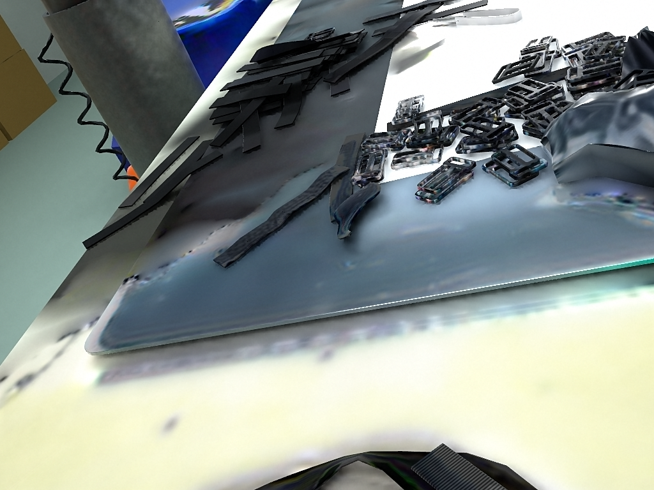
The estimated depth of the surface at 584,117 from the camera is 34.7 cm.
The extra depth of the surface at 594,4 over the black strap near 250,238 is 11.6 cm.
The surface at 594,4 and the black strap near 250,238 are 36.0 cm apart.
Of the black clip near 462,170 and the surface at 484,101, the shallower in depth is the black clip near 462,170.
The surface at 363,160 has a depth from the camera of 45.5 cm.
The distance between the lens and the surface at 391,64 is 60.6 cm.
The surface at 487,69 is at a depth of 51.7 cm.
